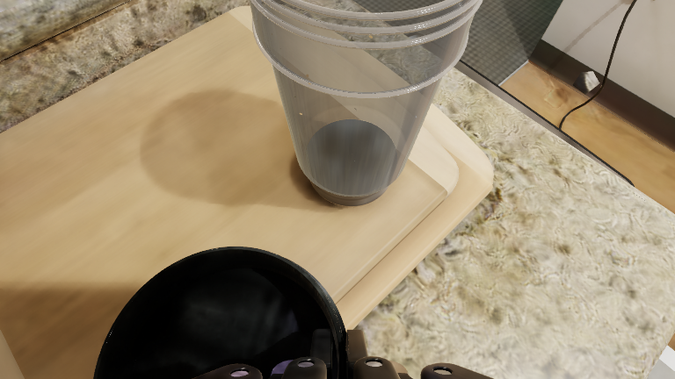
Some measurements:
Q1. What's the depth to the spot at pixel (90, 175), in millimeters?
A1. Depth: 294 mm.

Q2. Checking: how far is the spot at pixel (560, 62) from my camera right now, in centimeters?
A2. It's 151.4 cm away.

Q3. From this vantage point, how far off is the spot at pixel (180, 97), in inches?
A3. 13.1 in, roughly.

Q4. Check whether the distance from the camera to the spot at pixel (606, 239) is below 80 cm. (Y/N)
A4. Y

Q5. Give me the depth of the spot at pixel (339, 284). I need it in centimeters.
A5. Around 25.4 cm.

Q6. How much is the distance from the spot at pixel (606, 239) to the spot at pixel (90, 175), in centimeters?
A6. I get 41.1 cm.

